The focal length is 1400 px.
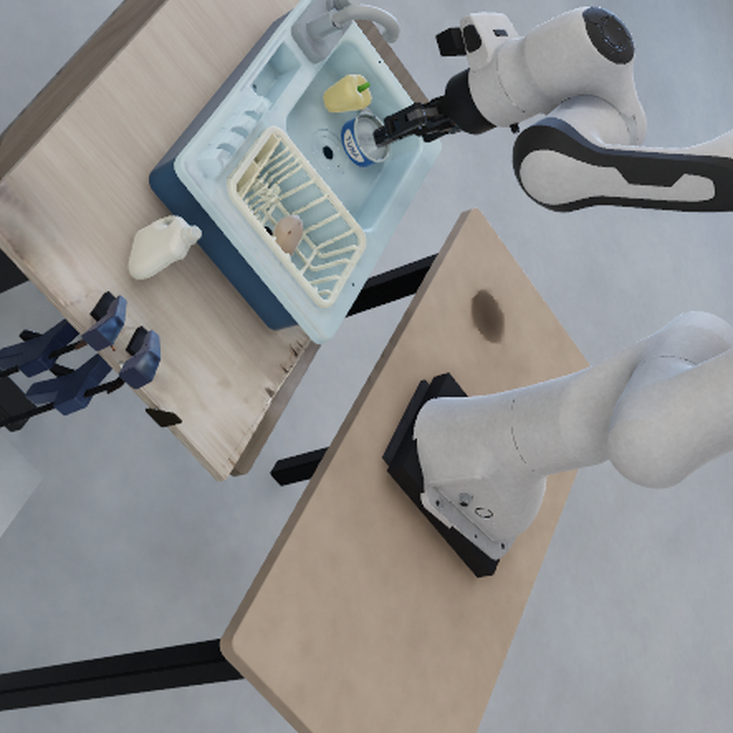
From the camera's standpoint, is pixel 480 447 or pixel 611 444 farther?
pixel 480 447

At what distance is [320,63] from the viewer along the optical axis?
166.0 centimetres

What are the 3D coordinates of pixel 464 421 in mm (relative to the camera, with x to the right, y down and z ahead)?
(118, 66, 1701)

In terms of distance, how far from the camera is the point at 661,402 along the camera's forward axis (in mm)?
1474

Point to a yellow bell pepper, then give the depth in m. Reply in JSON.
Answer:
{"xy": [346, 93], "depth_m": 1.698}

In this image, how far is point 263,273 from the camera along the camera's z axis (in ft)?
4.97

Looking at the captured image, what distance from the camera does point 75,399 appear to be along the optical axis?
146.6cm

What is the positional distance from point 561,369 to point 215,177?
0.77 metres

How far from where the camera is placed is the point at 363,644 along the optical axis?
5.352ft

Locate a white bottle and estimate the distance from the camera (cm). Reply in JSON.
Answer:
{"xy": [158, 242], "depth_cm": 145.3}

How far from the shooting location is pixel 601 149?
142.8 centimetres

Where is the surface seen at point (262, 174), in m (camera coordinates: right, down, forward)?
(-0.120, -0.221, 1.615)

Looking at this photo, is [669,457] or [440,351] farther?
[440,351]

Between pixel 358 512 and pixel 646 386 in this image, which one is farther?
pixel 358 512

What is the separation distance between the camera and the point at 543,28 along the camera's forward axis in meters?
1.49

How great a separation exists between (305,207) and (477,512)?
1.442ft

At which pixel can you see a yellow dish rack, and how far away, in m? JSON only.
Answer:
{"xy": [247, 171], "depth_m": 1.542}

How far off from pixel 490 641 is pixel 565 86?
2.378 feet

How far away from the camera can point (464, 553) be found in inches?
69.74

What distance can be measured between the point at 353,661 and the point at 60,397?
449 mm

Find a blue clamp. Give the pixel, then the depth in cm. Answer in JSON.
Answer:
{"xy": [55, 341], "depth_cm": 146.1}
